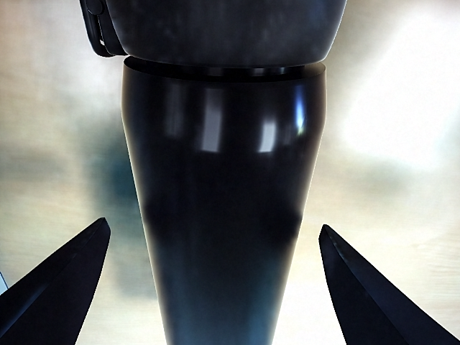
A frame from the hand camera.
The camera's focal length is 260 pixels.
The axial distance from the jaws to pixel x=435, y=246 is 1.9 in.
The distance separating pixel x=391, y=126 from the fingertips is 4.1 in.
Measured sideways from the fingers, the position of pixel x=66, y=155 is 3.0 in left.
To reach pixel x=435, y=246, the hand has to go right.
